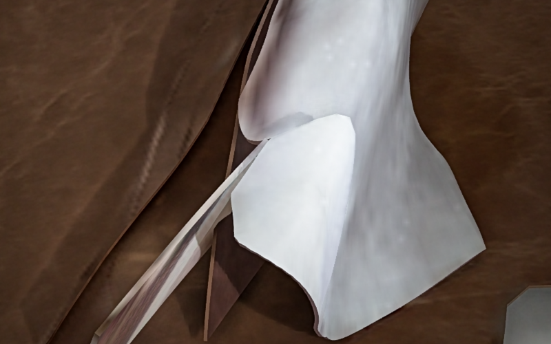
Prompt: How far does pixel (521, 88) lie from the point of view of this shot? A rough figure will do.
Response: 0.50 m

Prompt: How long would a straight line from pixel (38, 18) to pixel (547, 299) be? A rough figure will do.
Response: 0.16 m

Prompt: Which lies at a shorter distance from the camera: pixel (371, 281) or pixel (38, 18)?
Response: pixel (371, 281)

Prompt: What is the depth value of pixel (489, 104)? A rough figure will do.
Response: 0.49 m

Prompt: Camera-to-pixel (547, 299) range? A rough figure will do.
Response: 0.47 m

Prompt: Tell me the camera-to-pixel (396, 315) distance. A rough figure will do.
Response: 0.44 m

